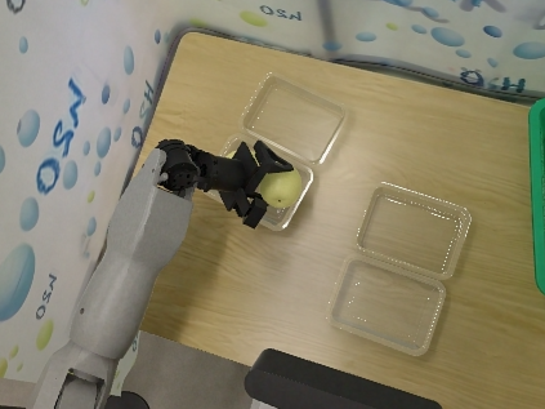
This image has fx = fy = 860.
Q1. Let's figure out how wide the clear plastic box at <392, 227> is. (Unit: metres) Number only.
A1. 0.16

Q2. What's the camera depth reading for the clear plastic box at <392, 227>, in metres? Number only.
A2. 1.55

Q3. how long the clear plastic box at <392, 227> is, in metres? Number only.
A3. 0.27

